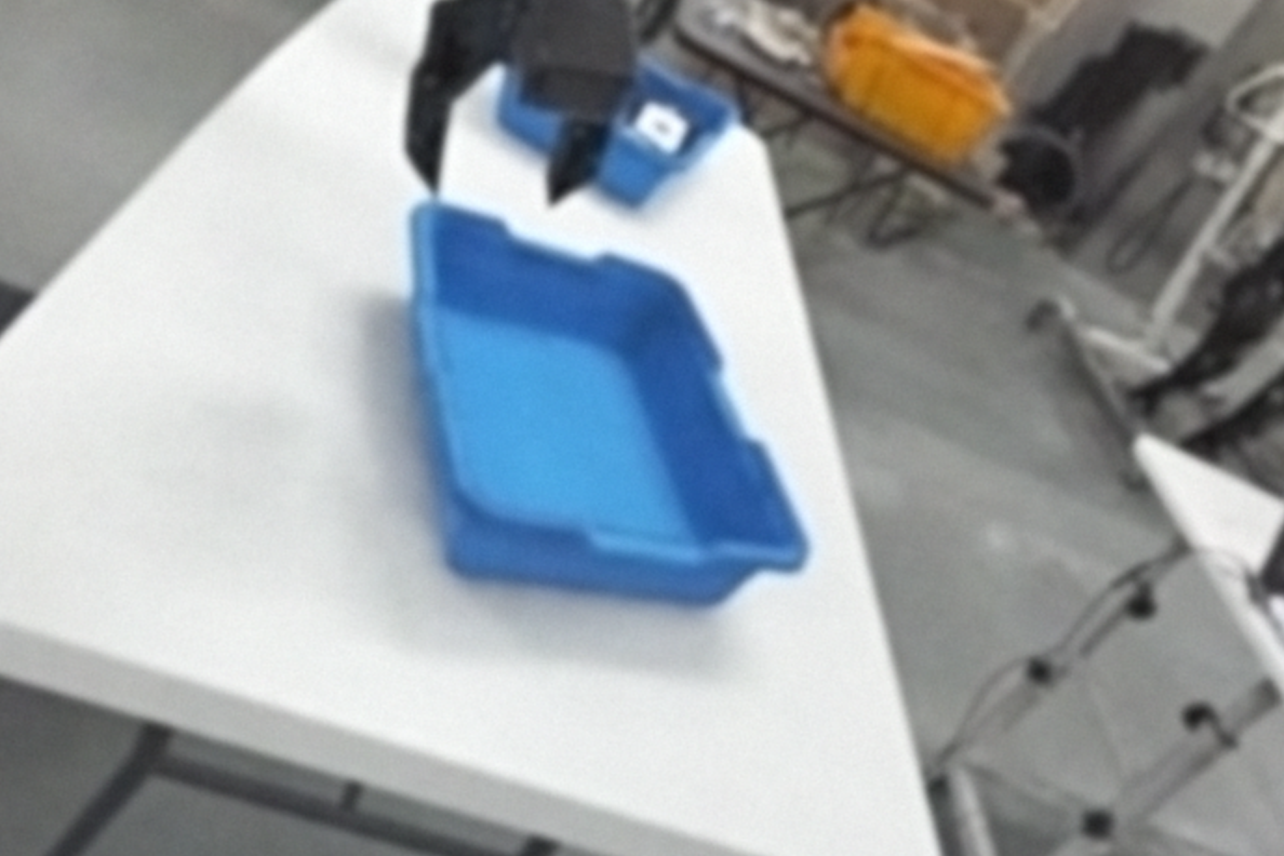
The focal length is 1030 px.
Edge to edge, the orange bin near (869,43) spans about 0.2 m.
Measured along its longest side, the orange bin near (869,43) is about 0.4 m.
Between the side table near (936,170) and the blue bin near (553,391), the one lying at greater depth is the side table.
